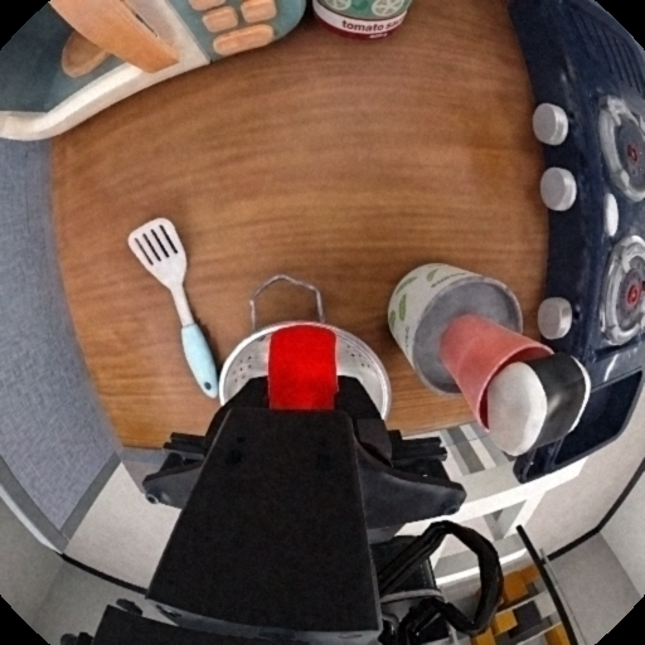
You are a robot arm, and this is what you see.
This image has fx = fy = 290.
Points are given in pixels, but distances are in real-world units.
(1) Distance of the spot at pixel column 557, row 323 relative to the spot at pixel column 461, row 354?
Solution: Around 10.5 cm.
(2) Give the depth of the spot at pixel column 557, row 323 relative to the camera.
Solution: Around 15.0 cm.
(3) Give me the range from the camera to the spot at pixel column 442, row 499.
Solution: Around 6.9 cm.
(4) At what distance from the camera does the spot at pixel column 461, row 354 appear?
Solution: Around 11.3 cm.
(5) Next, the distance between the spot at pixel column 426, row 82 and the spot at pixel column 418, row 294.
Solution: Around 14.1 cm.
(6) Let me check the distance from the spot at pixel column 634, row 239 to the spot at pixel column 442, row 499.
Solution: Around 22.7 cm.
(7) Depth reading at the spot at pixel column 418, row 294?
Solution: Around 14.0 cm.
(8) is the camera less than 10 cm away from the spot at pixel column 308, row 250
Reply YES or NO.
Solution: NO.
